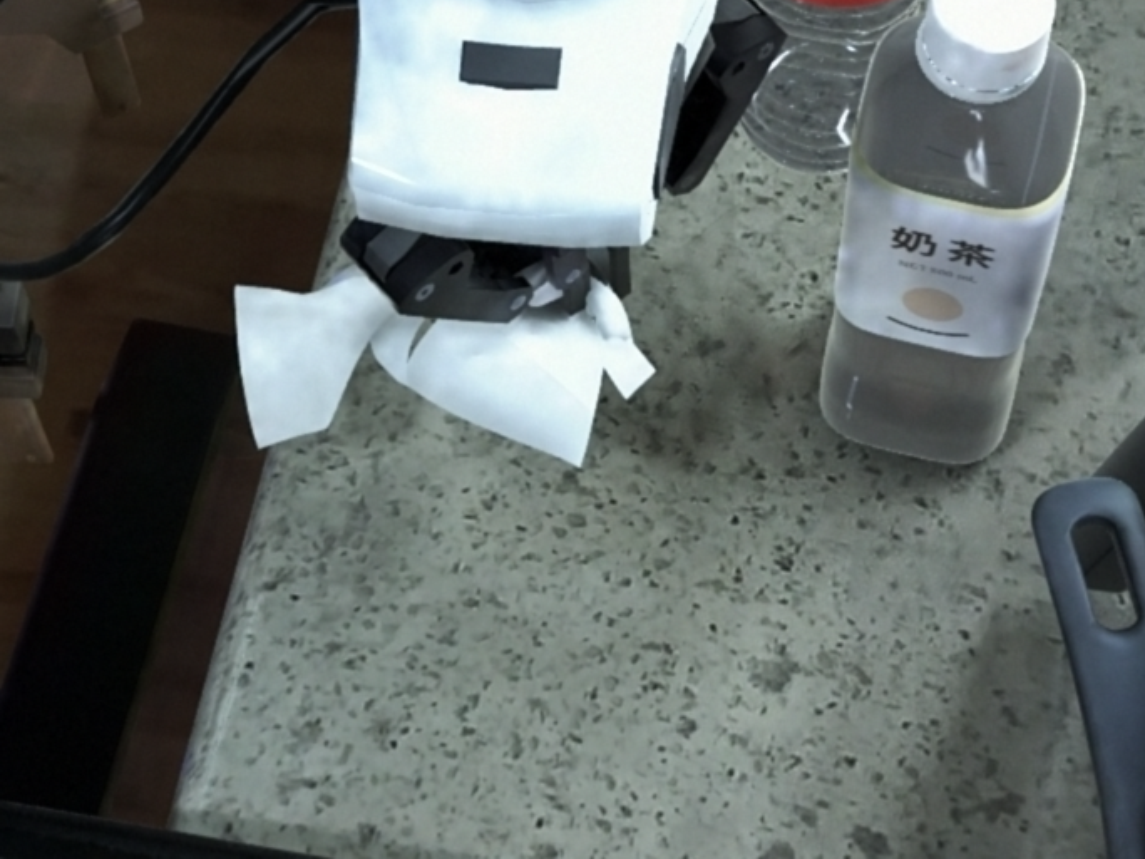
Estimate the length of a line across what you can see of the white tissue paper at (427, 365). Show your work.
Real span ≈ 12.3 cm
Endpoints: (241, 368), (649, 362)
Span in pixels = √((649 − 241)² + (368 − 362)²) = 408 px
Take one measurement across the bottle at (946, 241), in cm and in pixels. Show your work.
Real span ≈ 5.6 cm
Endpoints: (844, 219), (1049, 263)
Span in pixels = √((1049 − 844)² + (263 − 219)²) = 210 px
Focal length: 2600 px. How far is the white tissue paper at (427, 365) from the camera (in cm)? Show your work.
Depth = focal length × real span / span in pixels = 2600 × 12.3 / 408 = 78.4 cm
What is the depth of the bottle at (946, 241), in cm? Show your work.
Depth = focal length × real span / span in pixels = 2600 × 5.6 / 210 = 69.3 cm
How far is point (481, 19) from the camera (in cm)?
54.2
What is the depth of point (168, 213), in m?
1.844
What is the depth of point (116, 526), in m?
1.619
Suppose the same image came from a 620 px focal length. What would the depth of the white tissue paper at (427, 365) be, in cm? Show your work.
Depth = focal length × real span / span in pixels = 620 × 12.3 / 408 = 18.7 cm
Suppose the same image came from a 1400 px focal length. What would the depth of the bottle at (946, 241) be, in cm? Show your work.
Depth = focal length × real span / span in pixels = 1400 × 5.6 / 210 = 37.3 cm
